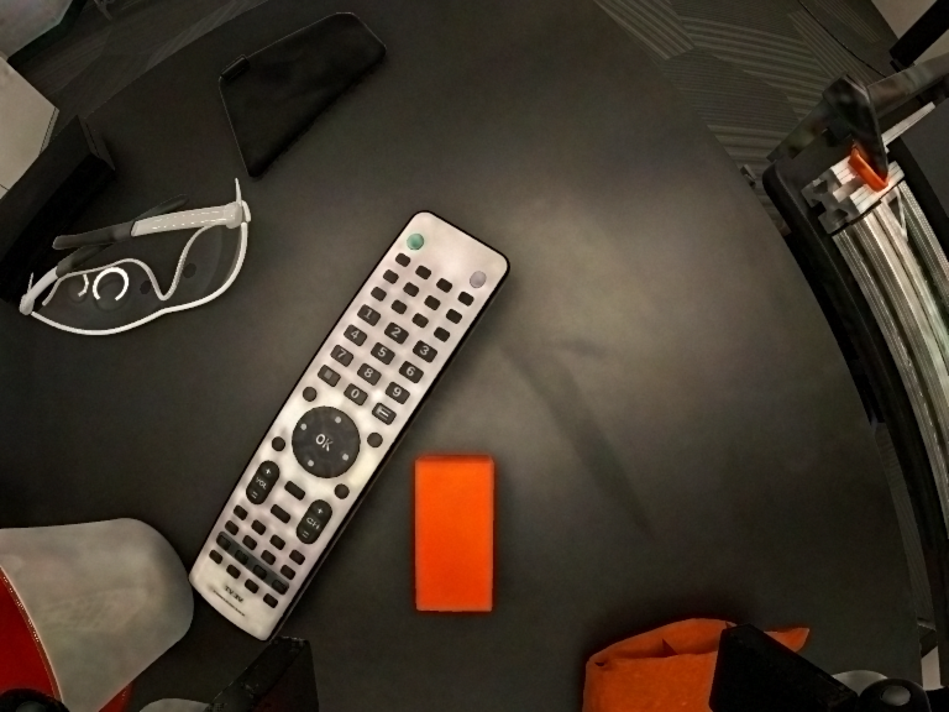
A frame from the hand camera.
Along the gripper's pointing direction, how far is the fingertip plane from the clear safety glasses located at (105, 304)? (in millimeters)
~100 mm
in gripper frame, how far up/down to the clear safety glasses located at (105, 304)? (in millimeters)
up 110 mm
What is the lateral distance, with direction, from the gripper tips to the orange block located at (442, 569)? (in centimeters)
left 2.2 cm
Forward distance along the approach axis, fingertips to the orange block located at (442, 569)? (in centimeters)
~7.7 cm
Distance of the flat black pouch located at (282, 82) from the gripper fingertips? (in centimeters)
~27.7 cm
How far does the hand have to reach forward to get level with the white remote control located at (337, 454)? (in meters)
~0.084 m
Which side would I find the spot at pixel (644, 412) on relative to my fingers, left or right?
right
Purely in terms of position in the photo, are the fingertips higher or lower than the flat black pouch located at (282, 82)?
lower
